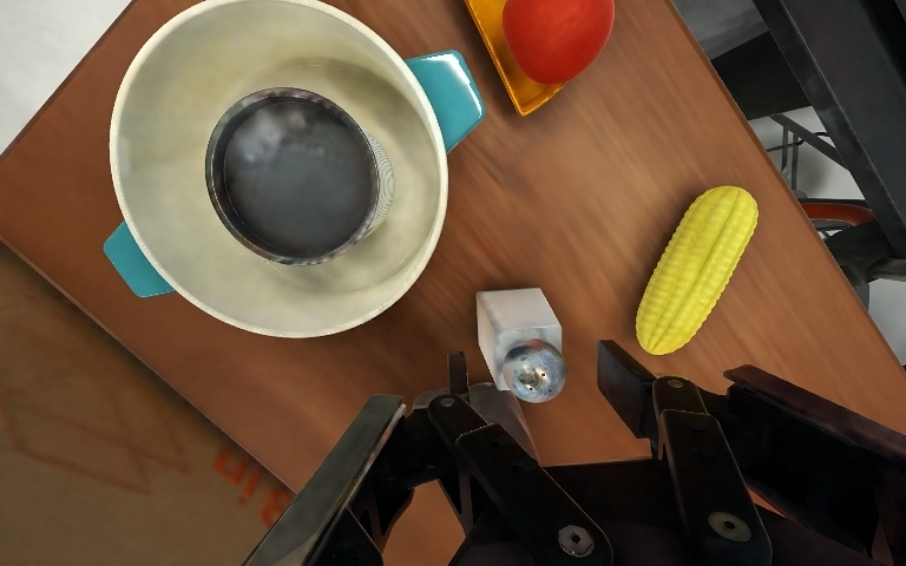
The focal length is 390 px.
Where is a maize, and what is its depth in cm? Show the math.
Position in the image: (722, 244)
Edge pixels: (650, 352), (738, 187)
Apparent size = √((738 − 650)² + (352 − 187)²) = 187 px
Actual size ≈ 9.1 cm
Depth = focal length × actual size / apparent size = 390 × 9.1 / 187 = 19.0 cm
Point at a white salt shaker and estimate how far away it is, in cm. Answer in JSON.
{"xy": [525, 368], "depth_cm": 14.6}
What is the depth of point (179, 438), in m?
0.22
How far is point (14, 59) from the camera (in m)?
0.86
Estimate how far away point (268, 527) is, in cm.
23.1
